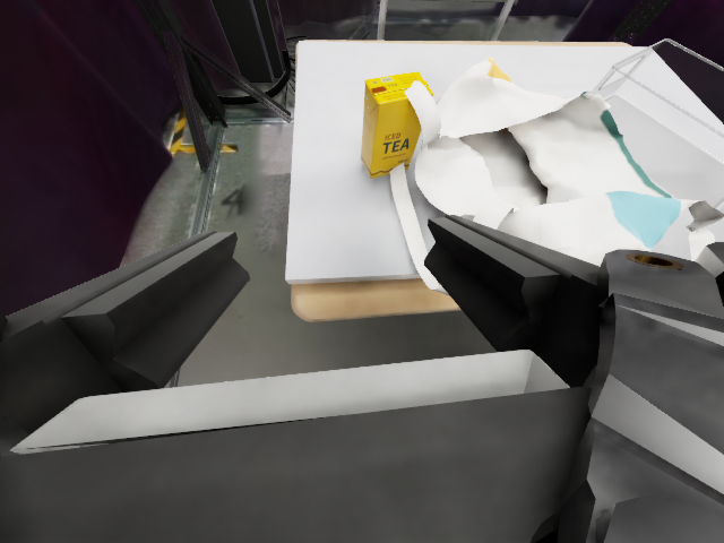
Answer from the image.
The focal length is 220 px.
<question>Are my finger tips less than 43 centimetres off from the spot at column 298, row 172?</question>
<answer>yes</answer>
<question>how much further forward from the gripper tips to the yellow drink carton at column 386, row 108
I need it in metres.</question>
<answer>about 0.169 metres</answer>
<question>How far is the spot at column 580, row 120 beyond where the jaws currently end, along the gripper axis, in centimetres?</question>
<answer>about 22.1 centimetres</answer>
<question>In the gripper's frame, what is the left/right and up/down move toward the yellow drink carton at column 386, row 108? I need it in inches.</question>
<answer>right: 2.1 inches, up: 3.4 inches</answer>
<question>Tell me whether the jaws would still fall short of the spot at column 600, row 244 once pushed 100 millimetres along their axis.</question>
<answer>no</answer>
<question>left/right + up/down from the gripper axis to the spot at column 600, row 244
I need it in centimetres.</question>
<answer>right: 24.8 centimetres, down: 3.6 centimetres</answer>
